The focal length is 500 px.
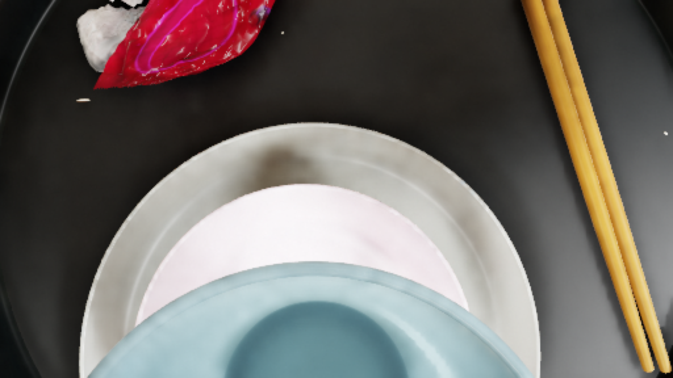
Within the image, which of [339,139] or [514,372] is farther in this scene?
[339,139]

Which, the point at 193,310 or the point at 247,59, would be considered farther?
the point at 247,59

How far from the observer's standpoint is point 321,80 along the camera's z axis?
0.236 meters

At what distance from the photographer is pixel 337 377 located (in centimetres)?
14.9

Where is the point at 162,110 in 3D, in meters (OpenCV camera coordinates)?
(-0.081, -0.036, 0.232)

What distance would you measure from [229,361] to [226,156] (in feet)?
0.319

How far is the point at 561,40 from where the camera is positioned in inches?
9.22

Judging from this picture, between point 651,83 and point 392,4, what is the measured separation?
5.15 inches

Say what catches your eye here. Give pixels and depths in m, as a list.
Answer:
- wooden chopstick [577, 141]: 0.230 m

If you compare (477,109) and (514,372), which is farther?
(477,109)

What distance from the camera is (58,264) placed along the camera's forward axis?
22.3 cm

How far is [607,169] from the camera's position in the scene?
0.228 meters

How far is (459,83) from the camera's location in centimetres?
23.8

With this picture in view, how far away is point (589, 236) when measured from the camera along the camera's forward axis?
9.15 inches

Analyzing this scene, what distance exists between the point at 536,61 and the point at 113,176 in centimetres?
20.6

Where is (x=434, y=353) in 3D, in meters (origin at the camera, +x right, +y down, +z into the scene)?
(0.021, 0.036, 0.108)

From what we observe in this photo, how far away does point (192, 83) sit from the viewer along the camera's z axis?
0.234 meters

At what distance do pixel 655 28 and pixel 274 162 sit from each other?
196 mm
